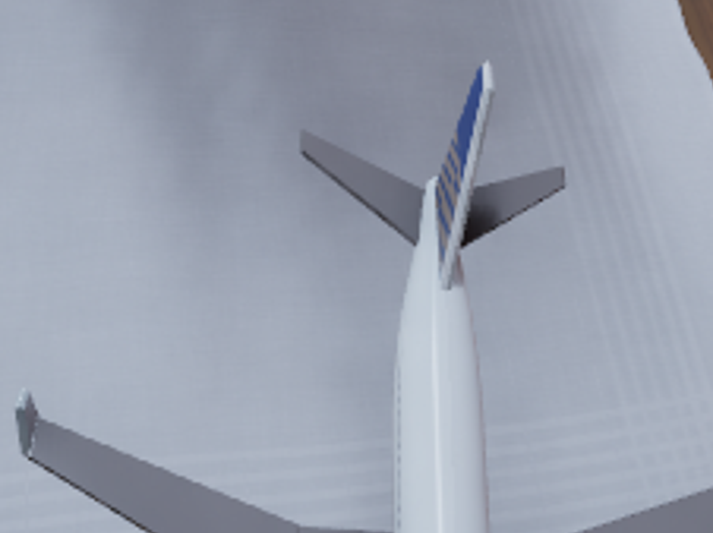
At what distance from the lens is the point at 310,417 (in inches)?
11.07

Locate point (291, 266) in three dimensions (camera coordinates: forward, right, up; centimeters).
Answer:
(30.1, -1.8, 0.0)

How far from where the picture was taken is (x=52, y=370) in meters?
0.277

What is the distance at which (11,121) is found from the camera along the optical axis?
311 millimetres

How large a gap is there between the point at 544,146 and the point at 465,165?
0.169 m

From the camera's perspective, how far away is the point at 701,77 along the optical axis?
14.46 inches

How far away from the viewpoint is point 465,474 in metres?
0.165

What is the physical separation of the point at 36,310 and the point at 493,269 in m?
0.127

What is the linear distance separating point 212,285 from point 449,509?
0.145 meters

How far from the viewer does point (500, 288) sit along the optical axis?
1.016ft

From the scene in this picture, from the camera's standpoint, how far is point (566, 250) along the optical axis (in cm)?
32.0

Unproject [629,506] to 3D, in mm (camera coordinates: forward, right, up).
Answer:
(282, 73, -63)

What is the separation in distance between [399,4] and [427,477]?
23.1cm

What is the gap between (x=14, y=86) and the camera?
1.040 feet

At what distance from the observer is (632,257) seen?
1.054 feet

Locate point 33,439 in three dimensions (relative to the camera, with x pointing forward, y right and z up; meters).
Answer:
(0.165, -0.047, -0.025)
